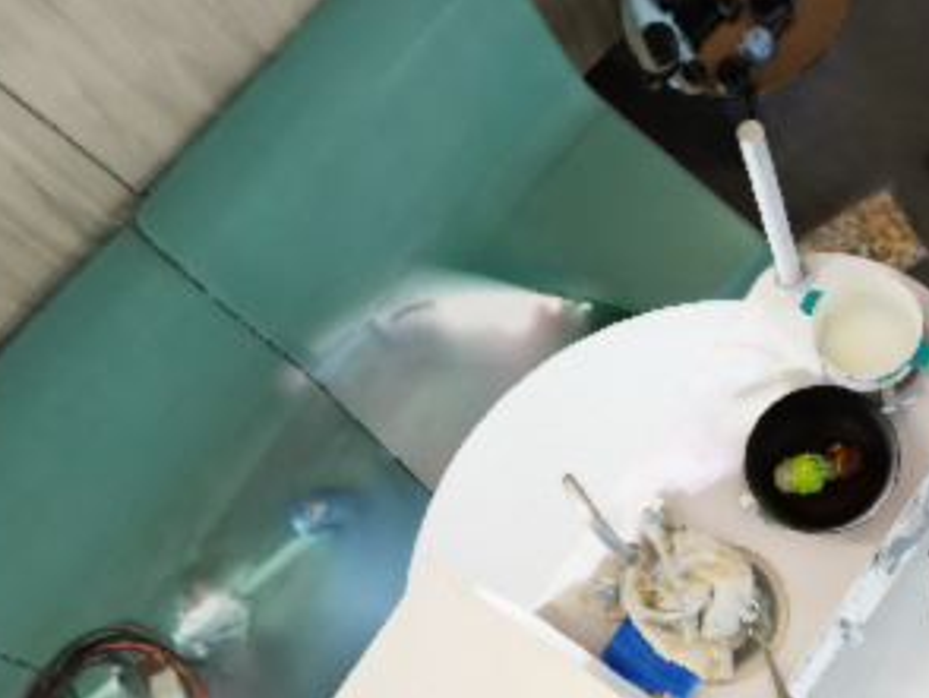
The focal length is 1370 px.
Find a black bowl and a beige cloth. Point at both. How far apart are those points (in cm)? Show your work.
Black bowl: at (838, 415), depth ≈ 156.0 cm
Beige cloth: at (680, 595), depth ≈ 154.3 cm
Offset in the image plane ≈ 27.4 cm
Depth offset = 156.0 − 154.3 = 1.7 cm
Total distance = √(offset in the image plane² + depth offset²) = √(27.4² + 1.7²) = 27.5 cm
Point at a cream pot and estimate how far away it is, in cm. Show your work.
Location: (873, 355)
Opposite edges: (849, 277), (887, 385)
Size in pixels = √((887 − 849)² + (385 − 277)²) = 114 px
True size ≈ 13.2 cm
Distance from the camera = focal length × true size ÷ size in pixels = 1370 × 13.2 ÷ 114 = 158.6 cm
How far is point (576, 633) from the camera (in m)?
1.62
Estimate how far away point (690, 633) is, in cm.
157.0
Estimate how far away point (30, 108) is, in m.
2.05
